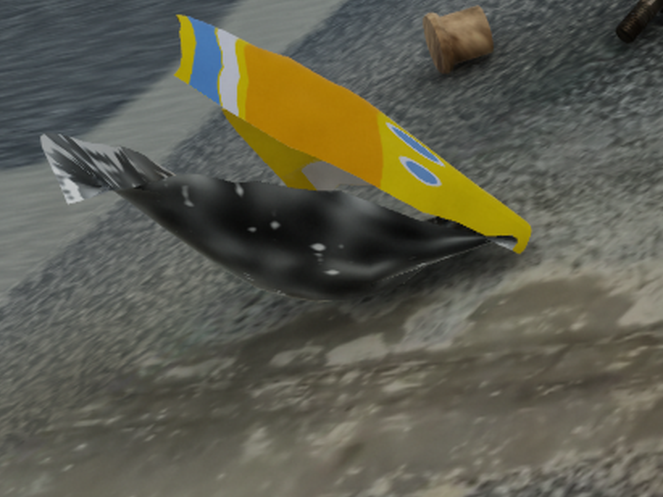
How far is the surface at 333,221 from the beige plug located at 446,44? (in inches) Round it. Just the number. -> 9
How far is the surface at 155,197 from the surface at 328,236? (in inches) Round it. Just the number. -> 2
How far is the surface at 520,233 from the torn yellow packet located at 262,223? (in inches) Round it. Just the number. -> 3
How far is the surface at 379,178 from the surface at 487,31? (in inches) Round it. Just the number. -> 8
The beige plug located at 446,44 — depth? (in inches) Round it. Just the number. -> 41
Say the depth of the torn yellow packet located at 262,223. (in inches) Round it. Just the number. -> 33
What depth would a depth sensor at the camera report for the surface at 520,233? (in inches) Round it. Just the number. -> 34
